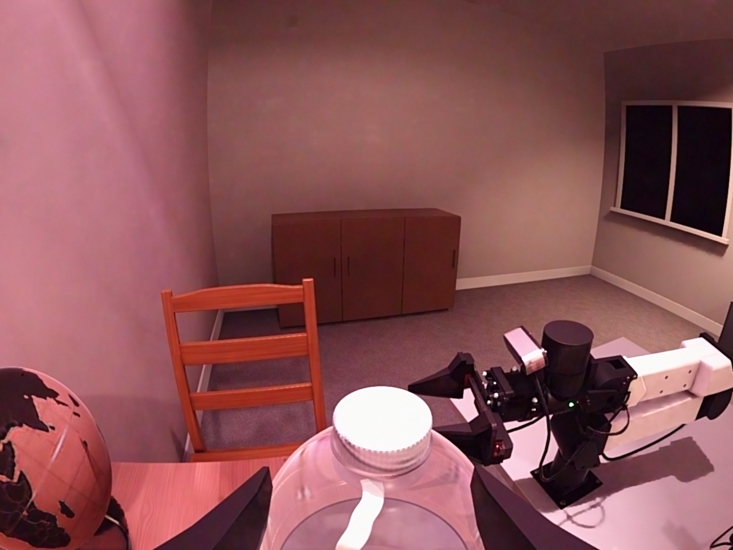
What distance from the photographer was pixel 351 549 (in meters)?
0.11

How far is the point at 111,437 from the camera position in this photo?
0.68 metres

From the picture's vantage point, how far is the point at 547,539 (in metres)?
0.06

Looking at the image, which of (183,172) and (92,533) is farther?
(183,172)

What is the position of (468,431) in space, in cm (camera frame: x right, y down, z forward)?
(10.2, 15.6, 32.2)

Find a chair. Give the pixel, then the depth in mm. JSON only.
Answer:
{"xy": [213, 399], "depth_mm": 875}

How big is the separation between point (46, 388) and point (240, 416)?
1.52 meters

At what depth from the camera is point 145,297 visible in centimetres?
110.0

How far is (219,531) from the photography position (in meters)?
0.07

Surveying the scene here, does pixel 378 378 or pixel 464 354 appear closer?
pixel 464 354

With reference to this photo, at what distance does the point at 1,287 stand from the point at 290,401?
2.520ft

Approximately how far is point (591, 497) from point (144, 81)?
170.8 centimetres

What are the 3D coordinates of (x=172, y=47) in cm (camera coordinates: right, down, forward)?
(-93.5, -109.5, 128.6)

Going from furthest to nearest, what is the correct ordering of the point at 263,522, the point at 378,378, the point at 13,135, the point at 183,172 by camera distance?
the point at 378,378 > the point at 183,172 > the point at 13,135 > the point at 263,522

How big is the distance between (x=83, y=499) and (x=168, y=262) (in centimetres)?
134.4

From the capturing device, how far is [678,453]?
1.351ft

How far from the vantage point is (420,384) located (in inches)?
16.72

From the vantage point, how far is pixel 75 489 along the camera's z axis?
0.23m
